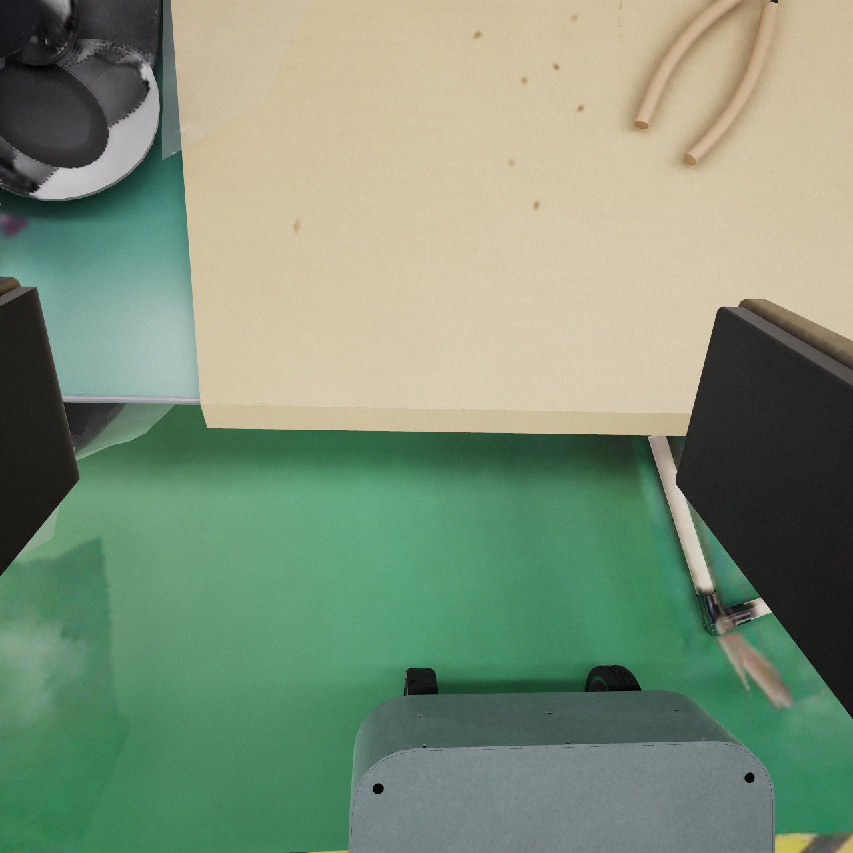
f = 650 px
The pliers at pixel (727, 119) sideways from the fingers: how far?
Options: 16 cm to the left | 16 cm to the right
16 cm to the right
Is the fingertip distance to the point at (358, 419) shorter than 40 cm?
Options: Yes | No
Yes
What's the left-right separation from the fingertips to the point at (507, 178)?
Options: 6 cm to the right | 6 cm to the left
6 cm to the right
